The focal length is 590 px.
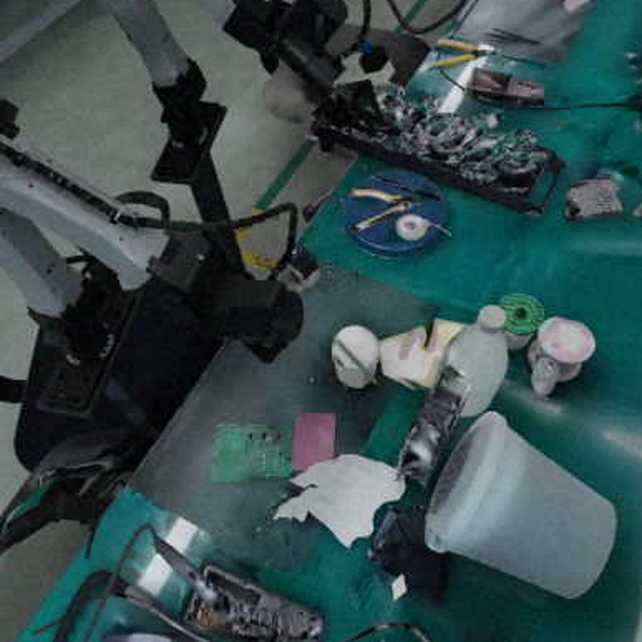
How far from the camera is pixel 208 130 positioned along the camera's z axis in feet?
3.688

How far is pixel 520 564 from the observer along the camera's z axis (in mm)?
626

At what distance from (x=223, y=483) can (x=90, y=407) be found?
0.750ft

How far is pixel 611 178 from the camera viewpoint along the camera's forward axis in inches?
39.30

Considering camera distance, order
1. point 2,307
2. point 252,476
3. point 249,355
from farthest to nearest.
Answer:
point 2,307 → point 249,355 → point 252,476

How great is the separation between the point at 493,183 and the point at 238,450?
0.622 metres

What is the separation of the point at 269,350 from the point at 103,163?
6.152 feet

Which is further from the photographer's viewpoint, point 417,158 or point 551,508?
point 417,158

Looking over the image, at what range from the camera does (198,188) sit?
121.5 cm

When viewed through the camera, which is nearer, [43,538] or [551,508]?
[551,508]

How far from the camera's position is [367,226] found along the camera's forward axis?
3.139 ft

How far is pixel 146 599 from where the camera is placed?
721mm

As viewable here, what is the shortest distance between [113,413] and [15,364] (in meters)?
0.832

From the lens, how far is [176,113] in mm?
1017

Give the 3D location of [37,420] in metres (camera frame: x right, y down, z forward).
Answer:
(-0.588, 0.204, 1.245)

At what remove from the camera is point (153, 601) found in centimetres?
72.0

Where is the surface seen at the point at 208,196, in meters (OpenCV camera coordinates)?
(-0.237, -0.263, 1.232)
